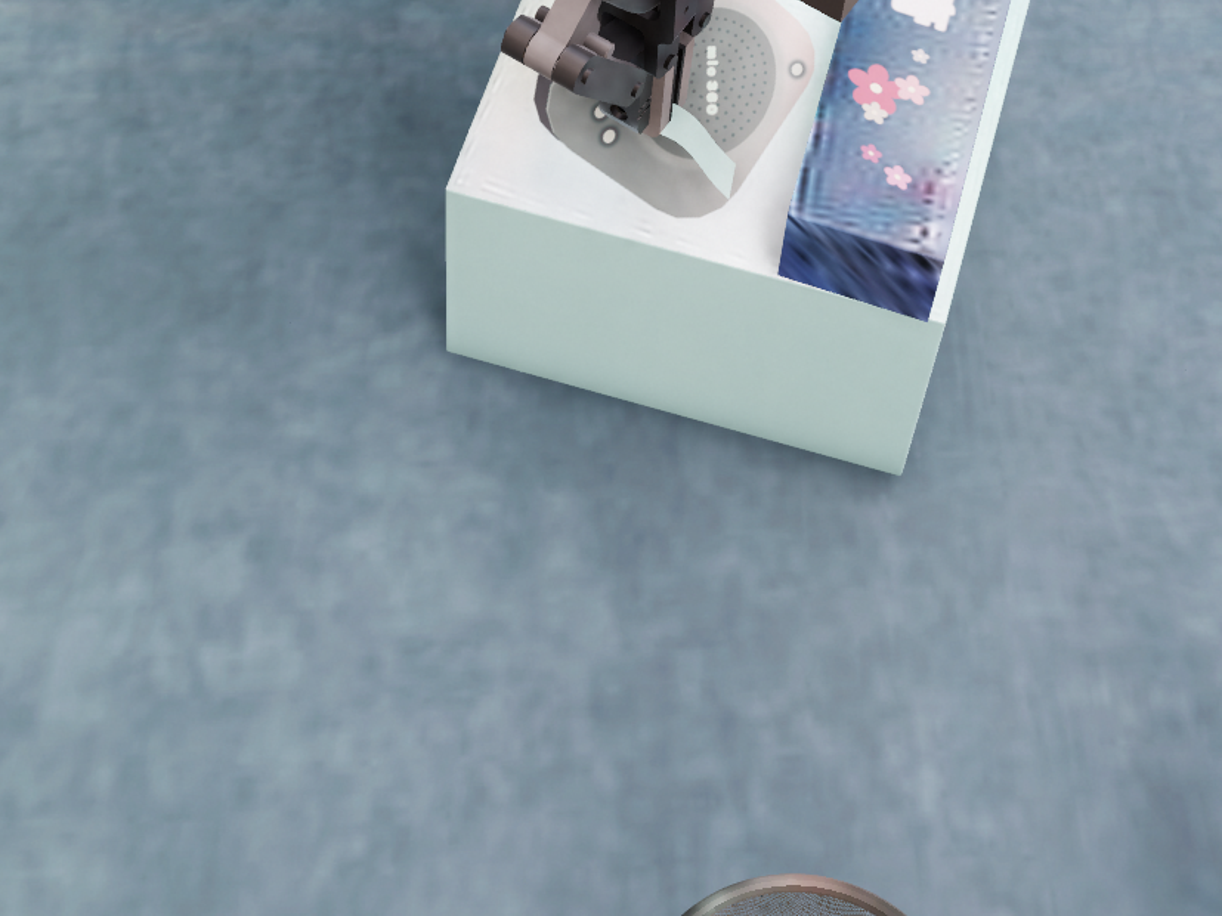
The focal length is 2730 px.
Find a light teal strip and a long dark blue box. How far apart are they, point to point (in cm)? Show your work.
Light teal strip: pixel (717, 164), depth ≈ 83.2 cm
Long dark blue box: pixel (875, 87), depth ≈ 84.2 cm
Difference in the image plane ≈ 5.4 cm
Depth difference = 84.2 − 83.2 = 1.0 cm
Straight-line distance = √(difference in the image plane² + depth difference²) = √(5.4² + 1.0²) = 5.5 cm
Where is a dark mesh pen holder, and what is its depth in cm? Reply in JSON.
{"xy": [761, 887], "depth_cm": 73.7}
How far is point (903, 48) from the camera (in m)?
0.851
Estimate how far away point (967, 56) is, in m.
0.850
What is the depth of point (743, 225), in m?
0.853
